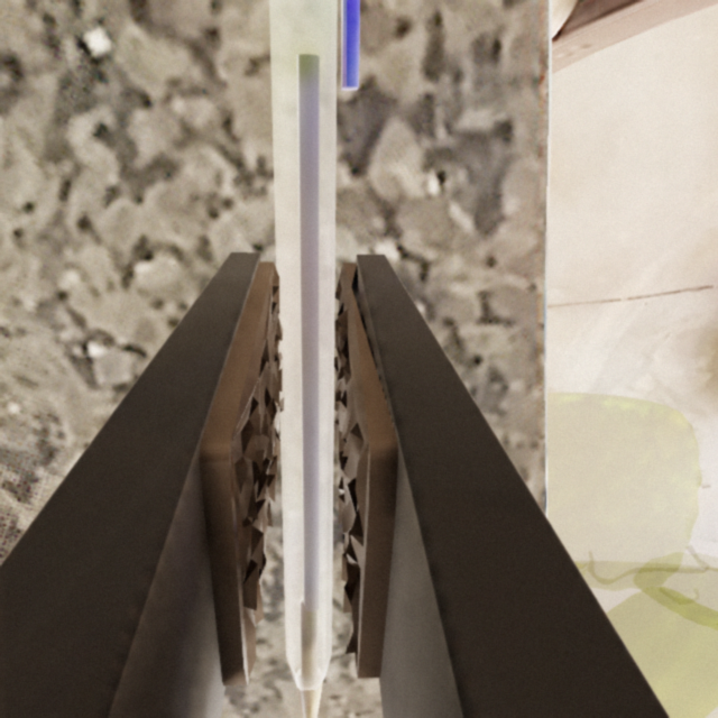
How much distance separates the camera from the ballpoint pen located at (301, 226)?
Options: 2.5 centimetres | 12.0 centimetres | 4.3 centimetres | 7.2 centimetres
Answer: 7.2 centimetres
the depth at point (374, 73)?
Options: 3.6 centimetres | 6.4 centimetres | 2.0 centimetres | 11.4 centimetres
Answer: 11.4 centimetres
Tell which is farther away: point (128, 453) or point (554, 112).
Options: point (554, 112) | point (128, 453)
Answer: point (554, 112)
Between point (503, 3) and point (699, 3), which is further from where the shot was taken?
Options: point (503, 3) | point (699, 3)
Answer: point (699, 3)
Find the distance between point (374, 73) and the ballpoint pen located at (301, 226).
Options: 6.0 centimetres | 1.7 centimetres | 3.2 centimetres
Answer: 6.0 centimetres
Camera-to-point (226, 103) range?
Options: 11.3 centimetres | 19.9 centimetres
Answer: 11.3 centimetres
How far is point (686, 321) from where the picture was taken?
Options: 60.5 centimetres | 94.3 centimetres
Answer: 94.3 centimetres
